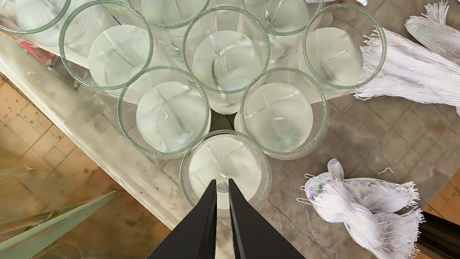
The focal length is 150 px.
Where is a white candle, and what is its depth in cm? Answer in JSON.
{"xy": [145, 126], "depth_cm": 15.5}
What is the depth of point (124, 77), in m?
0.160
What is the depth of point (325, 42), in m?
0.166
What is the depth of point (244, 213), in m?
0.066
